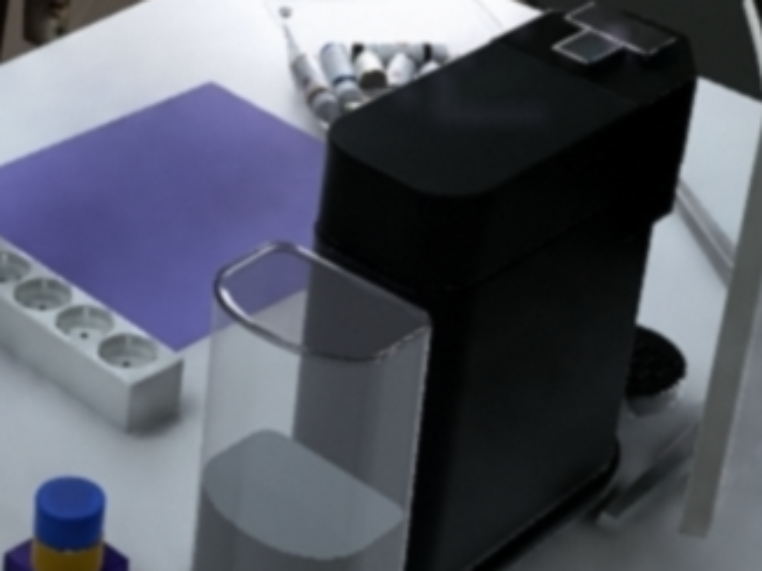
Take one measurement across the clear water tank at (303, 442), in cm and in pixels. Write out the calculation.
Physical size ≈ 11.8 cm
Opposite edges: (203, 433), (414, 452)
Apparent size = √((414 − 203)² + (452 − 433)²) = 212 px
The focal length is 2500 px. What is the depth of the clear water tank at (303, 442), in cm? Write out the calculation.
Distance = focal length × physical size ÷ apparent size = 2500 × 11.8 ÷ 212 = 139.2 cm
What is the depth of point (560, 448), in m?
1.524
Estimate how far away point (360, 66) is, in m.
2.012
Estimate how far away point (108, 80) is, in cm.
202.1
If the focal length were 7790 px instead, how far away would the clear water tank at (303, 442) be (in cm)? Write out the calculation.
Distance = focal length × physical size ÷ apparent size = 7790 × 11.8 ÷ 212 = 433.6 cm
